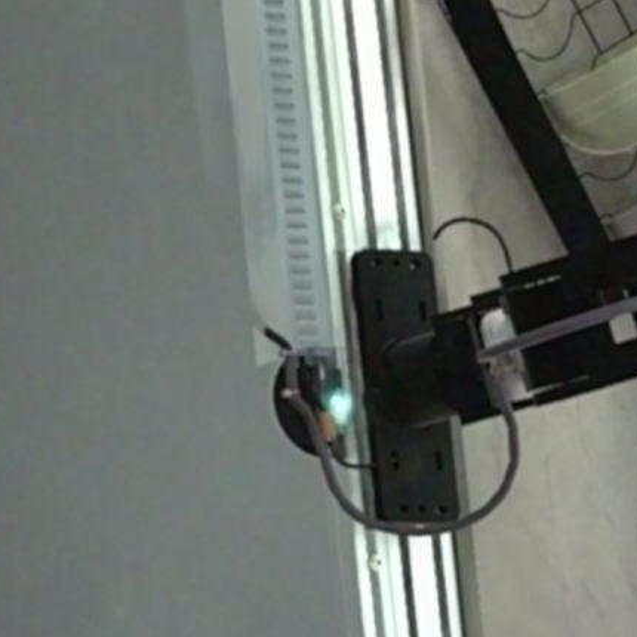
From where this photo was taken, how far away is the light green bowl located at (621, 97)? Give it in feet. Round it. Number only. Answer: 11
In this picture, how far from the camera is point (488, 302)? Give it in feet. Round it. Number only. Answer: 11
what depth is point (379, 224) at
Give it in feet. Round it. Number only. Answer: 11
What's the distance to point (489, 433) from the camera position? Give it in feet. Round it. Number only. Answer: 11
